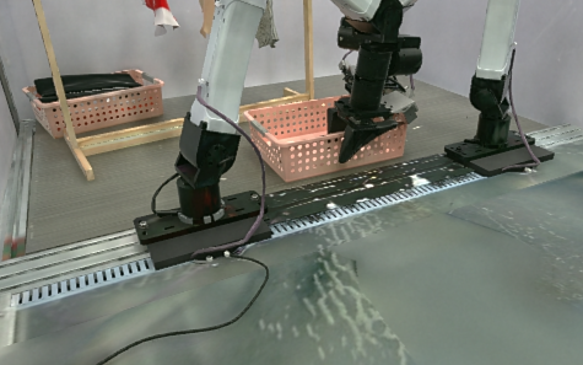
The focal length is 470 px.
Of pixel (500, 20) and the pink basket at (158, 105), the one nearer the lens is pixel (500, 20).
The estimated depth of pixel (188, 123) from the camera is 68.5 cm.
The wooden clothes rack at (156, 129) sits 108.0 cm from the camera.
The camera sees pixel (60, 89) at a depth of 94.5 cm.
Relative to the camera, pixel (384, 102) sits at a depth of 87.5 cm.
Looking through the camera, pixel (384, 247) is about 67.5 cm away.
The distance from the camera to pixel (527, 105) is 121.0 cm.
